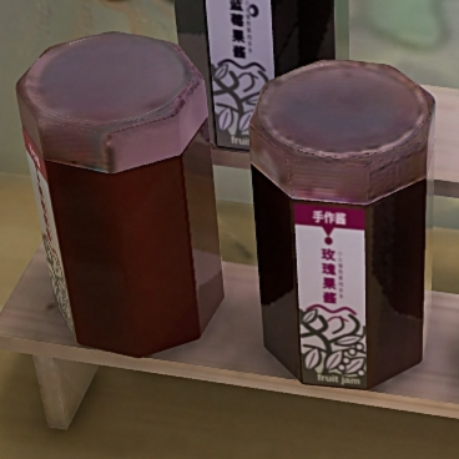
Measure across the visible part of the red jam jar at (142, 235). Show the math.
Physical size: about 6.9 cm
Opposite edges: (43, 245), (218, 229)
Size in the image = sqrt((218 - 43)^2 + (245 - 229)^2) = 176 px
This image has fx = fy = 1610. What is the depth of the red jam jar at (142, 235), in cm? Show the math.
Distance = focal length * physical size / size in the image = 1610 * 6.9 / 176 = 63.1 cm
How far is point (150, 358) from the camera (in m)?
0.66
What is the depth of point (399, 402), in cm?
65.2
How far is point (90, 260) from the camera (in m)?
0.63
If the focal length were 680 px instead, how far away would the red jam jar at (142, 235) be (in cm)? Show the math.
Distance = focal length * physical size / size in the image = 680 * 6.9 / 176 = 26.7 cm
